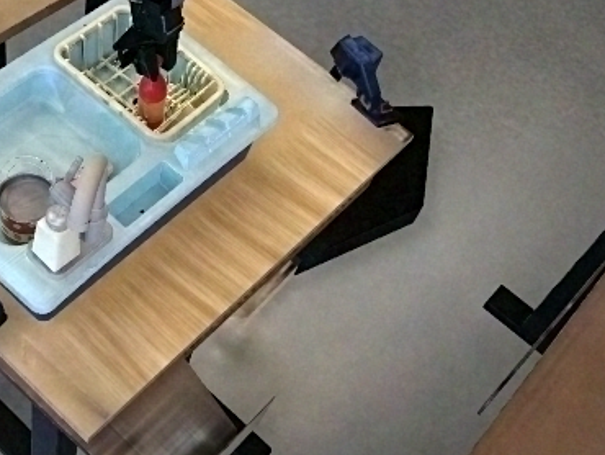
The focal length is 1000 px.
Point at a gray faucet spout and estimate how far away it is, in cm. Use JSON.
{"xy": [97, 166], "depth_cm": 92.1}
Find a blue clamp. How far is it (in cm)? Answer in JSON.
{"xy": [360, 54], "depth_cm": 129.3}
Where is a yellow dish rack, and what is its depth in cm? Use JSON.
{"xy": [193, 110], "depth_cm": 117.8}
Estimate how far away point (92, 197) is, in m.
0.908
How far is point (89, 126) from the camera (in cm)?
120.1
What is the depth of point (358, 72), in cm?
129.6
